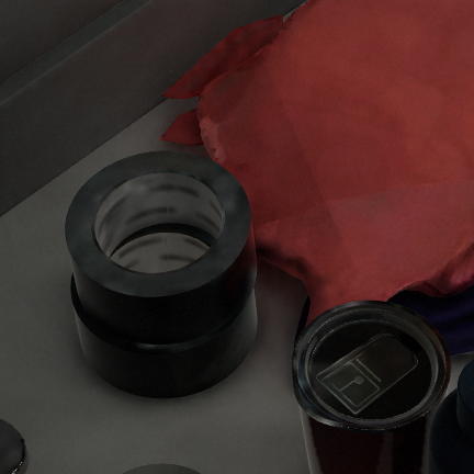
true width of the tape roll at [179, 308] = 0.4 feet
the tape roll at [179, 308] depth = 5.0 feet
